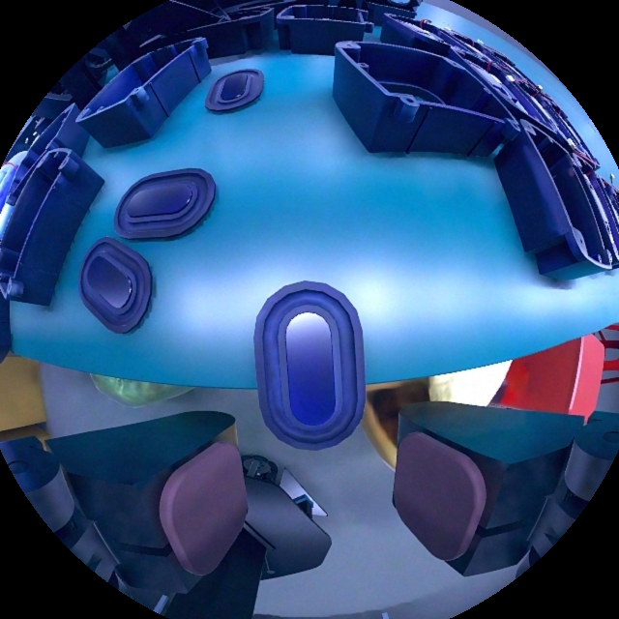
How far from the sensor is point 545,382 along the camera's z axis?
1.559 ft

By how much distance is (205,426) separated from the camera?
0.052 metres

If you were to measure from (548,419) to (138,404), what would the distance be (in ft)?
2.006

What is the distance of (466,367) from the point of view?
2.66 inches

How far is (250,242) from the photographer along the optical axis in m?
0.072

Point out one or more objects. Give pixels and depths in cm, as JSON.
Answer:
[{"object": "dark oval speaker component", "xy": [125, 290], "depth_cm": 6.6}, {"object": "dark blue housing", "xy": [460, 126], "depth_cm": 5.9}]

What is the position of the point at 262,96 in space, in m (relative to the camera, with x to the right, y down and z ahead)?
(-0.024, -0.109, 0.083)

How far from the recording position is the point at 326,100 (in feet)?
0.270

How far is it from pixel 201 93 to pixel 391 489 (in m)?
1.156

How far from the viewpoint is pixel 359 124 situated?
0.231ft

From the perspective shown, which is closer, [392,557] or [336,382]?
[336,382]

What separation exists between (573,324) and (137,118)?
0.818 feet

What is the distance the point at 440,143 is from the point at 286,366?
107mm

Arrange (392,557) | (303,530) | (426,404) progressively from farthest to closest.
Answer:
(392,557), (303,530), (426,404)

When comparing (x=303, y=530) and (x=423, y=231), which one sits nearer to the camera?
(x=423, y=231)

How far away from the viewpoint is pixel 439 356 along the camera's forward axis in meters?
0.068

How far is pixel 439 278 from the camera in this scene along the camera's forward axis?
0.234 feet

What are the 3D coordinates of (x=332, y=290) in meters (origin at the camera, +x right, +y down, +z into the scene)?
(0.007, -0.005, 0.067)
